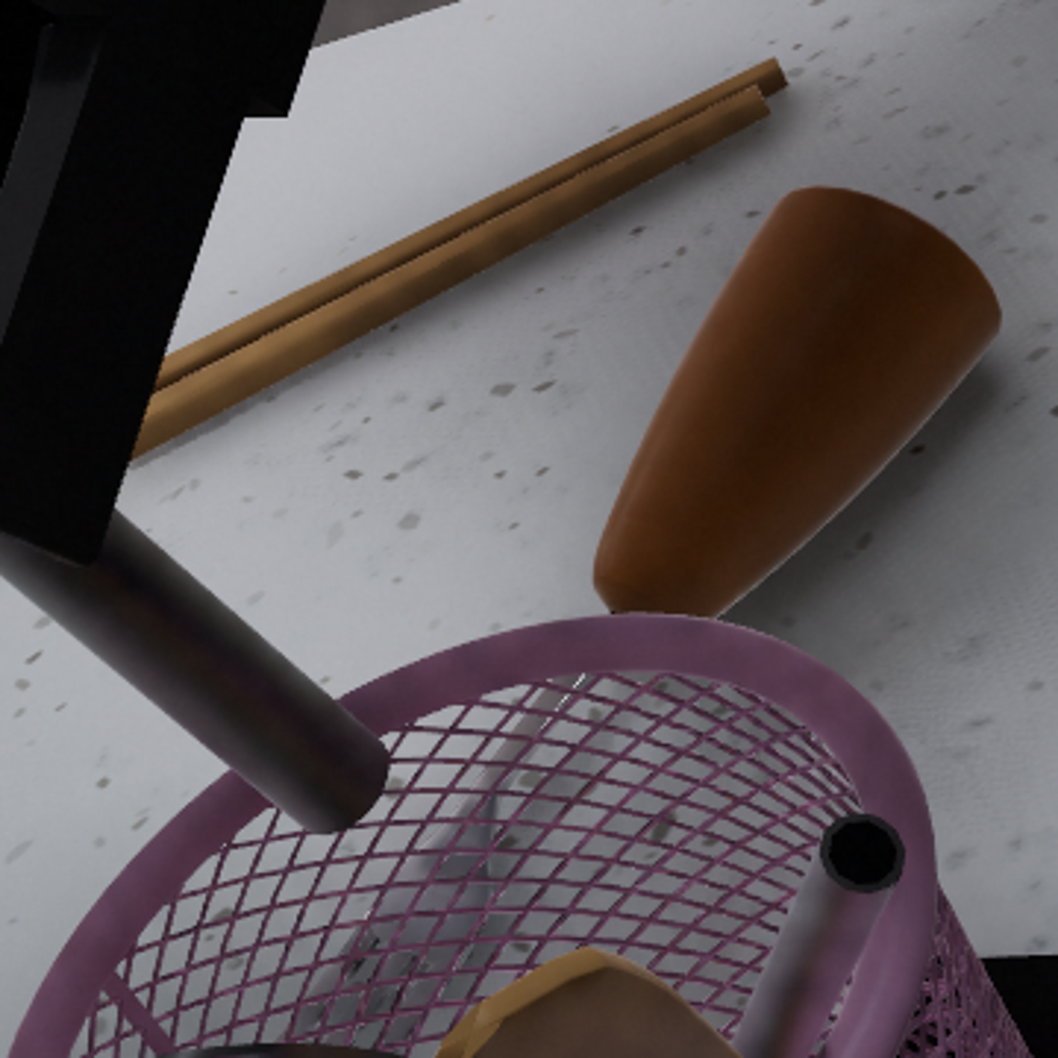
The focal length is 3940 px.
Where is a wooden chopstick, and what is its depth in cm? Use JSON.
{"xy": [542, 221], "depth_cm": 57.4}
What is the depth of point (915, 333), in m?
0.484
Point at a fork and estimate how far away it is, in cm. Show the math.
Location: (780, 439)
Edges: (684, 352), (863, 486)
Span in pixels = sqrt((863 - 684)^2 + (486 - 352)^2) = 224 px
Actual span ≈ 2.8 cm
Depth = focal length * actual span / span in pixels = 3940 * 2.8 / 224 = 49.2 cm
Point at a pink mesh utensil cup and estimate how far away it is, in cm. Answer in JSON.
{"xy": [236, 803], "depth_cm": 35.6}
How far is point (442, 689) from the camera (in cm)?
35.3
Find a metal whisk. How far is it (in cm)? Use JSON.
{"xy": [198, 665], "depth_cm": 31.4}
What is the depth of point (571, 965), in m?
0.237
